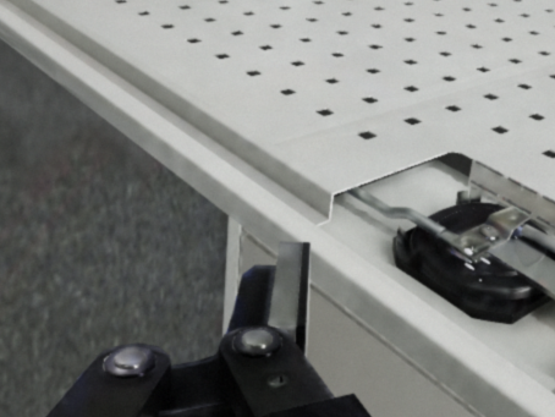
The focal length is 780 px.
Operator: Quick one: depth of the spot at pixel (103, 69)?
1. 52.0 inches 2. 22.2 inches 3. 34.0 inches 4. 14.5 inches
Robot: 2
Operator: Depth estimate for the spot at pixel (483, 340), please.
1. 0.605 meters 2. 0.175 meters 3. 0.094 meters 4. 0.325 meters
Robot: 4
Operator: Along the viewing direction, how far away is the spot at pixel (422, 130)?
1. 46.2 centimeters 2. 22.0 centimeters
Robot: 1
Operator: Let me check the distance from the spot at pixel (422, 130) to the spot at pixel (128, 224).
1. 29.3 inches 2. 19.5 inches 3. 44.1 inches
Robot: 3
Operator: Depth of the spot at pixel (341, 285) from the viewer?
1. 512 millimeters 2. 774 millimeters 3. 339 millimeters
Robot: 3
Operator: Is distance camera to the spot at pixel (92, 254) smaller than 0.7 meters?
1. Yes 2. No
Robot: 2
